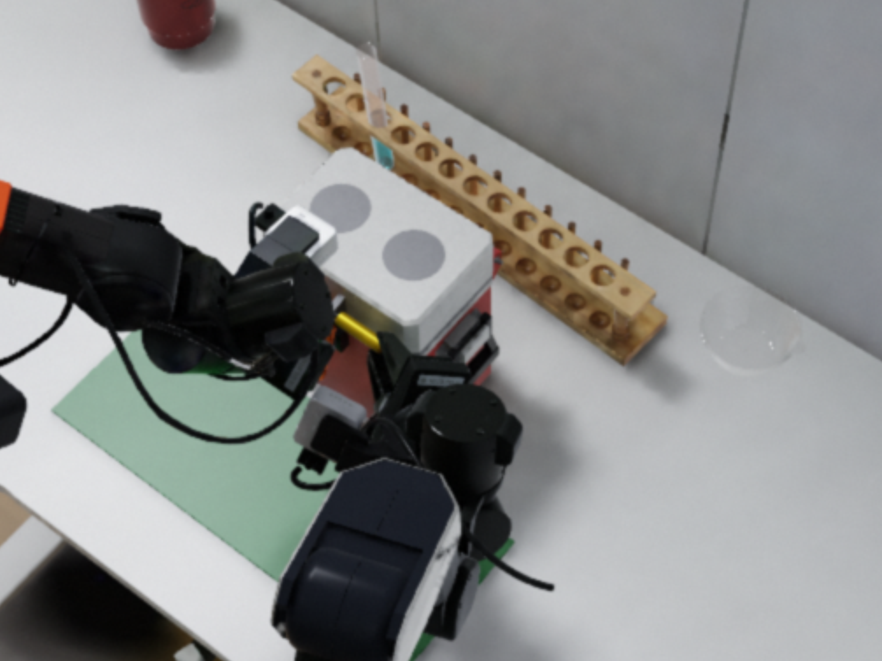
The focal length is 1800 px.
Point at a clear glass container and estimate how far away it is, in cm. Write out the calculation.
Pixel: (732, 316)
Edge pixels: (709, 352), (792, 304)
Apparent size = sqrt((792 - 709)**2 + (352 - 304)**2) = 96 px
Physical size ~ 8.3 cm
Distance = focal length * physical size / apparent size = 1800 * 8.3 / 96 = 155.6 cm
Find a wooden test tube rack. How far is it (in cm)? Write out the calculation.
Pixel: (628, 323)
Edge pixels: (295, 72), (655, 334)
Apparent size = sqrt((655 - 295)**2 + (334 - 72)**2) = 445 px
Physical size ~ 41.4 cm
Distance = focal length * physical size / apparent size = 1800 * 41.4 / 445 = 167.5 cm
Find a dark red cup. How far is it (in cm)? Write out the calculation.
Pixel: (169, 20)
Edge pixels: (136, 0), (215, 0)
Apparent size = 215 - 136 = 79 px
Physical size ~ 7.9 cm
Distance = focal length * physical size / apparent size = 1800 * 7.9 / 79 = 180.0 cm
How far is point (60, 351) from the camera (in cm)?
162.8
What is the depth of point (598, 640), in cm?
145.5
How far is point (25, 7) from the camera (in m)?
1.86
